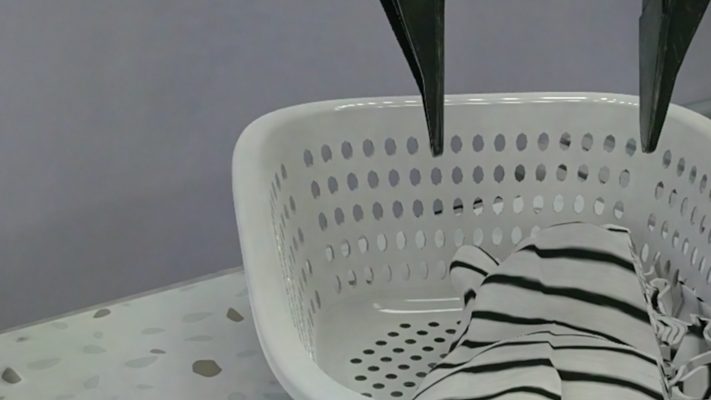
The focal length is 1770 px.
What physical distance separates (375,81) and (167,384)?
27.6 cm

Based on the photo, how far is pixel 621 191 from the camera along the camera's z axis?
35.16 inches

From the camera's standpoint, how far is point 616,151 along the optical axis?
0.893 m

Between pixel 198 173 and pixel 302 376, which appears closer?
pixel 302 376

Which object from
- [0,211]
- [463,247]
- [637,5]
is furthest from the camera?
[637,5]

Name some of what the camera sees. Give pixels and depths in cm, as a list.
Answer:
- white plastic laundry basket [273,274]: 69.2 cm

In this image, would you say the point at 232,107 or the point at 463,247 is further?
the point at 232,107

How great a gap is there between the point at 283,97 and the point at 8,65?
174mm

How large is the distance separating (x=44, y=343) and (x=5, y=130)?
11.2cm

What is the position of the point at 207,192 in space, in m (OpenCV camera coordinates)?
(-0.082, -0.004, 0.992)

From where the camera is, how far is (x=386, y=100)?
0.887 m

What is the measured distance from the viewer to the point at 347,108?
0.881 metres

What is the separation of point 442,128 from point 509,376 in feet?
0.344

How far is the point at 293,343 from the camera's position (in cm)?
63.6

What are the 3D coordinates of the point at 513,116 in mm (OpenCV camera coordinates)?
(80, -42, 894)

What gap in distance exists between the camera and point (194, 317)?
896 millimetres

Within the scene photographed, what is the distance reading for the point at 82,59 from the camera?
916 millimetres

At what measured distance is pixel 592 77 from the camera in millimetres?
1139
